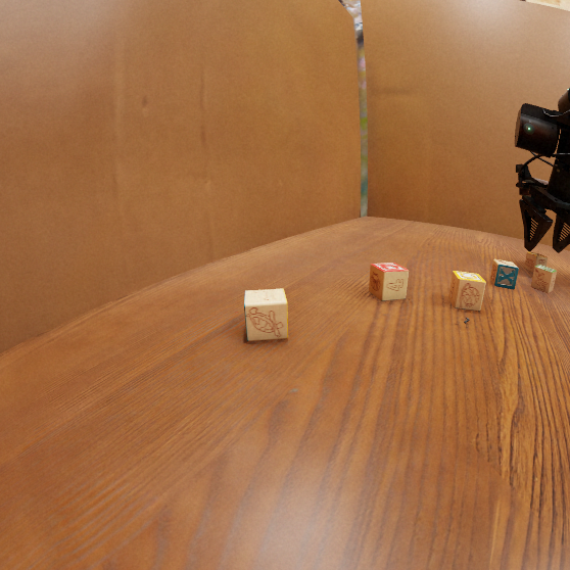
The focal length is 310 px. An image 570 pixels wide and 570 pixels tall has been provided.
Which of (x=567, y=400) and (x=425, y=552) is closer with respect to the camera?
(x=425, y=552)

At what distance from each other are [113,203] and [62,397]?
0.232m

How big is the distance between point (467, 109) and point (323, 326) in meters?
0.950

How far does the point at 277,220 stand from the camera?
1.943ft

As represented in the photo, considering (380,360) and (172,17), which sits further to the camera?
(172,17)

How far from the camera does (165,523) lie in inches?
3.33

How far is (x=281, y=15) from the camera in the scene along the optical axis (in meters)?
0.482

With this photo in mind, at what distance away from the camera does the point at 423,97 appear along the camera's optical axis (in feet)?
2.667

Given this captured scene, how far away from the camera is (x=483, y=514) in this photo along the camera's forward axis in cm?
7.8

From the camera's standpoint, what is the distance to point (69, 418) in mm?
136

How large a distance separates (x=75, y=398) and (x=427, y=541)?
201mm

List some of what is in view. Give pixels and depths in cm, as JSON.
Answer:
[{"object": "red topped block", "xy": [383, 277], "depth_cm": 27.9}, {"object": "yellow topped block", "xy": [470, 297], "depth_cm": 25.9}]

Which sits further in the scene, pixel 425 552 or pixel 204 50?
pixel 204 50

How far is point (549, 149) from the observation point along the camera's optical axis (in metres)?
0.299

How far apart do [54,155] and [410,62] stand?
103.8 cm

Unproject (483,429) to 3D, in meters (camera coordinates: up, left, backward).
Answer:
(-0.070, -0.101, -0.122)

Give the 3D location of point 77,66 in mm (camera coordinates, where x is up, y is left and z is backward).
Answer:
(244, 219, -225)

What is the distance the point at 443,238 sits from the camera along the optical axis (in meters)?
0.655
